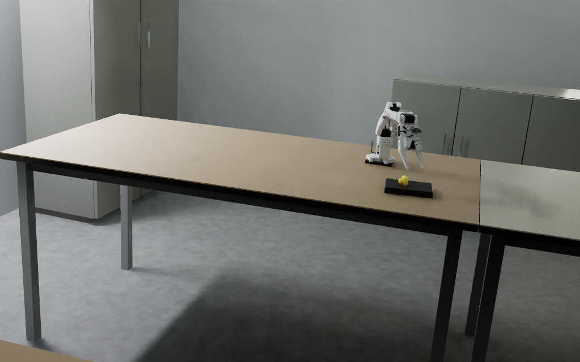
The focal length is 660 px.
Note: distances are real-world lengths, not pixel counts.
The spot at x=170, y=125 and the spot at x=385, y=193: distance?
1.13 meters
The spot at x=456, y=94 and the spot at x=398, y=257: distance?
1.04 meters
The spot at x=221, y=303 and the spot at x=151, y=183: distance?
0.89 meters
